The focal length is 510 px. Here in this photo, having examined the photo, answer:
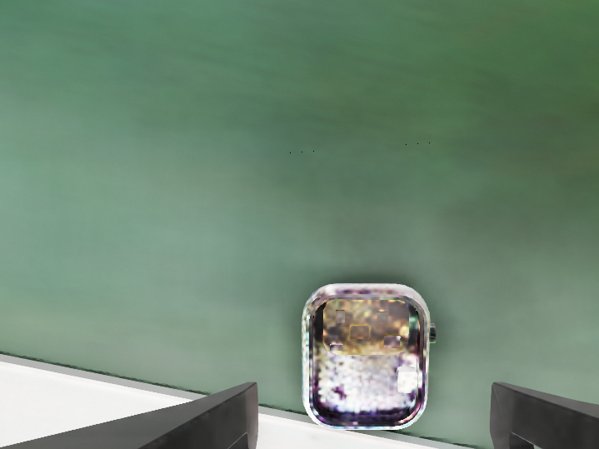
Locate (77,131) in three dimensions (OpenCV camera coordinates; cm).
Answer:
(-6.6, -2.8, 15.9)

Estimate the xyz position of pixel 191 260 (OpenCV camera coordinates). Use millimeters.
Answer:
(-34, 11, 164)

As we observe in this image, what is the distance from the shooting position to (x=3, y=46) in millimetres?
156

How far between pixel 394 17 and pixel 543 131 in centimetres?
5.6

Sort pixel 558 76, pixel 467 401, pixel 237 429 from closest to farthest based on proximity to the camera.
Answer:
pixel 237 429 → pixel 558 76 → pixel 467 401

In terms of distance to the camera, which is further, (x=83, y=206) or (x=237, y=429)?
(x=83, y=206)

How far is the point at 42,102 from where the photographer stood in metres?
0.158

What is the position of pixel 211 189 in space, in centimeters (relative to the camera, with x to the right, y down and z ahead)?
(-2.7, -1.1, 16.0)

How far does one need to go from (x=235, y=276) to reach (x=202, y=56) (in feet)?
0.223

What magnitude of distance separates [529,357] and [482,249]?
0.040 meters

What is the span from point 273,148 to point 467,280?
0.242 feet

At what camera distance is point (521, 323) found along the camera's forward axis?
0.161 m

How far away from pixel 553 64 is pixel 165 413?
0.138m

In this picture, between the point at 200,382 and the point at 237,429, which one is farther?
the point at 200,382

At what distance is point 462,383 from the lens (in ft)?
0.544

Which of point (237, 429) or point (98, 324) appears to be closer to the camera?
point (237, 429)

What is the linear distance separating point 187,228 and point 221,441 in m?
0.078

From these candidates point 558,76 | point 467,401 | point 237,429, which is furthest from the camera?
point 467,401

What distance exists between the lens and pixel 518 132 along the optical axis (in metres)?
0.150

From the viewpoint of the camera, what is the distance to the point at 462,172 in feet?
0.502

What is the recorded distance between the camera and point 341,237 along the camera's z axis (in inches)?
6.28

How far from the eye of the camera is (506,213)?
0.154m

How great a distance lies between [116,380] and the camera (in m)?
0.172
